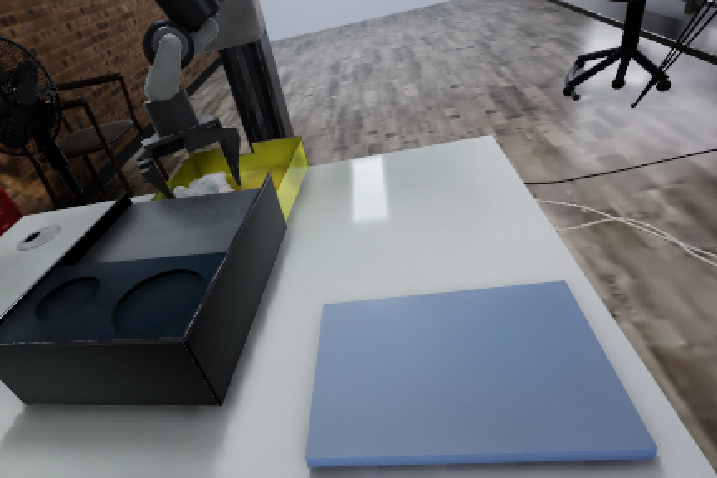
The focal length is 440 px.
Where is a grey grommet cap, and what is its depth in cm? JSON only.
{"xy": [47, 236], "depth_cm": 68.8}
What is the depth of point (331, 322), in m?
0.39
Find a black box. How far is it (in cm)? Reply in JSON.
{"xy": [156, 307], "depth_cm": 36.2}
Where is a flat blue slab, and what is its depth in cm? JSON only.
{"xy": [429, 364], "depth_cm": 33.1}
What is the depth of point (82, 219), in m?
0.71
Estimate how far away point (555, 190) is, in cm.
179.8
